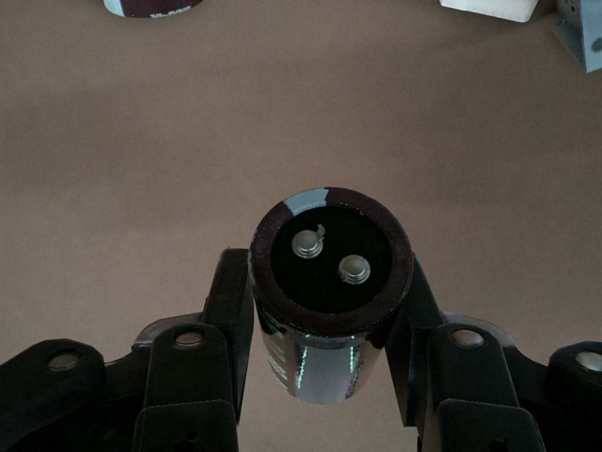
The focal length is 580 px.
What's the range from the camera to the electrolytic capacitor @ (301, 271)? 105 mm from the camera.
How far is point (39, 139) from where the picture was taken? Approximately 219 mm.
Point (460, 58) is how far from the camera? Somewhere near 196 mm.
